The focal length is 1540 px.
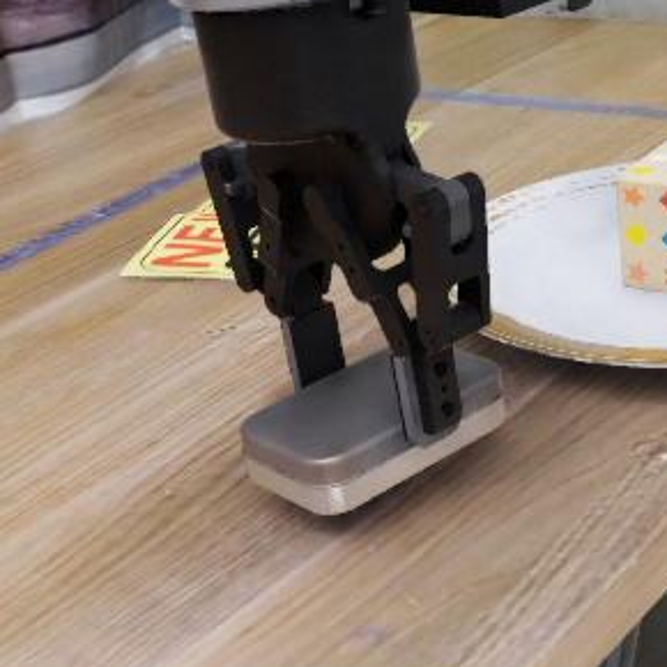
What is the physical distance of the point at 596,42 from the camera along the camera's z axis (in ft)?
3.863

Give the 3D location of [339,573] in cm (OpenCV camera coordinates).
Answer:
(0.2, 8.5, 54.8)

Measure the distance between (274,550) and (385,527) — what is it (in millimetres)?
41

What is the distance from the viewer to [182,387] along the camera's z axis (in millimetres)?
705

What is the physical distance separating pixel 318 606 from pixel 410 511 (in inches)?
2.55

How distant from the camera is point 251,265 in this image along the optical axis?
605mm

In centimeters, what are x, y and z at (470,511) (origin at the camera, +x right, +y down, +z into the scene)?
(5.1, 6.6, 57.4)

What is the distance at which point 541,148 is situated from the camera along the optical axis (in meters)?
0.956

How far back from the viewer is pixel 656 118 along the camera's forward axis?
982 mm

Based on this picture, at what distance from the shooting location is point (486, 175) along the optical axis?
0.921m

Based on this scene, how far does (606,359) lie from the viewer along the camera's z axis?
63.1cm

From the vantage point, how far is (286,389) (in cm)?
68.9

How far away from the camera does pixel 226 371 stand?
71.5 cm

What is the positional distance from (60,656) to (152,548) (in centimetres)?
6.7

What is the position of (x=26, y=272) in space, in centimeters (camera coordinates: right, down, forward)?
(-17.3, -3.5, 87.0)

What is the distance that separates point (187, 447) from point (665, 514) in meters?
0.206

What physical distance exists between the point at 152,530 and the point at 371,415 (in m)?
0.096

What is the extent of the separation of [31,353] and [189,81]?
0.509 m
